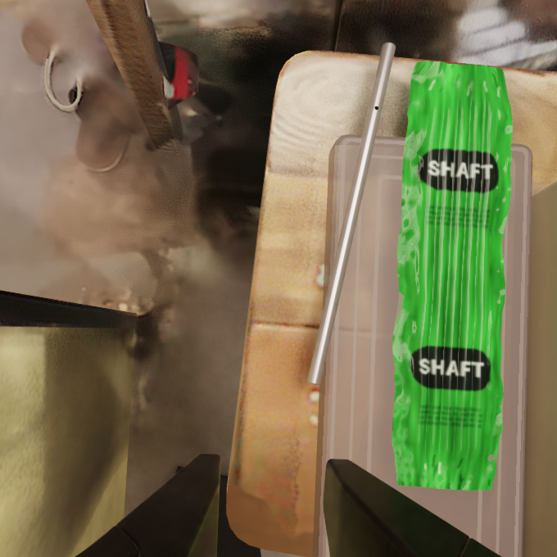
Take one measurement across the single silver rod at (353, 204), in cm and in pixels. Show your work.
True size ~ 20.4 cm
Edge pixels: (313, 384), (390, 42)
Size in pixels = sqrt((390 - 313)**2 + (384 - 42)**2) = 351 px
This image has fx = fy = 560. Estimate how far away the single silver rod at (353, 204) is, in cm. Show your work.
Distance = focal length * true size / size in pixels = 560 * 20.4 / 351 = 32.5 cm
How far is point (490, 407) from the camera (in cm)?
32.3
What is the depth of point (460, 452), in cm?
31.9
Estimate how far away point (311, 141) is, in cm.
35.3
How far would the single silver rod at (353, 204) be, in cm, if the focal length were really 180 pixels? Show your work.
Distance = focal length * true size / size in pixels = 180 * 20.4 / 351 = 10.5 cm
